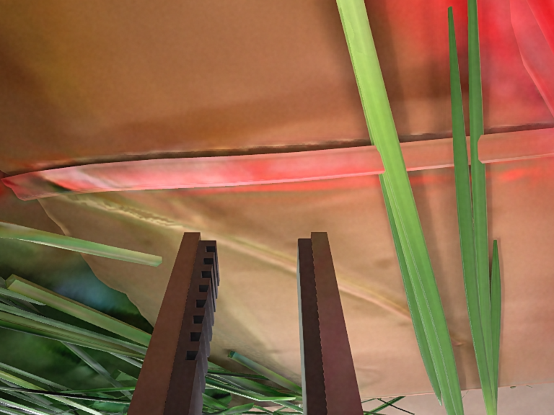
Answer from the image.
distance from the spot at [416, 289] to the long thin green leaf at [488, 315]?
a. 2.2 centimeters
b. 6.1 centimeters
c. 4.3 centimeters
d. 3.0 centimeters
=> c. 4.3 centimeters
What's the camera's distance to the long thin green leaf at [488, 315]?
a. 37.0 centimeters
b. 22.1 centimeters
=> b. 22.1 centimeters
Between the spot at [456, 84] and the spot at [71, 83], how far is it?
a. 6.4 centimeters
b. 15.6 centimeters
c. 24.4 centimeters
d. 10.0 centimeters
=> d. 10.0 centimeters
Estimate depth: the spot at [71, 83].
a. 24.6 centimeters
b. 13.2 centimeters
=> b. 13.2 centimeters
Find the depth of the spot at [158, 352].
a. 12.2 centimeters
b. 17.8 centimeters
c. 8.4 centimeters
d. 25.8 centimeters
=> c. 8.4 centimeters
How far does the camera sit from the spot at [416, 289]?
a. 42.7 centimeters
b. 20.4 centimeters
=> b. 20.4 centimeters
How big is the depth gap between the spot at [277, 174] and the spot at [456, 84]?
a. 0.9 centimeters
b. 4.7 centimeters
c. 1.6 centimeters
d. 2.7 centimeters
=> d. 2.7 centimeters
